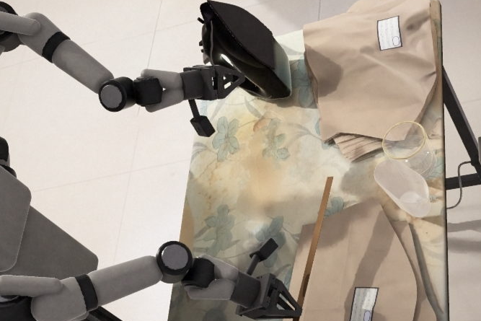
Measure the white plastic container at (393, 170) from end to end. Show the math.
Physical size ≈ 13.9 cm
Endpoints: (380, 161), (429, 210)
Size in pixels = √((429 − 380)² + (210 − 161)²) = 69 px
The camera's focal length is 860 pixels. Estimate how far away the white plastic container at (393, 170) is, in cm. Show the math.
Distance = focal length × physical size / size in pixels = 860 × 13.9 / 69 = 173.2 cm
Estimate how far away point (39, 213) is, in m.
1.839
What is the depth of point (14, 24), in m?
1.684
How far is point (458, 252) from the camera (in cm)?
266.9
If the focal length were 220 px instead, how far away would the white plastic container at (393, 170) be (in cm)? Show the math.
Distance = focal length × physical size / size in pixels = 220 × 13.9 / 69 = 44.3 cm
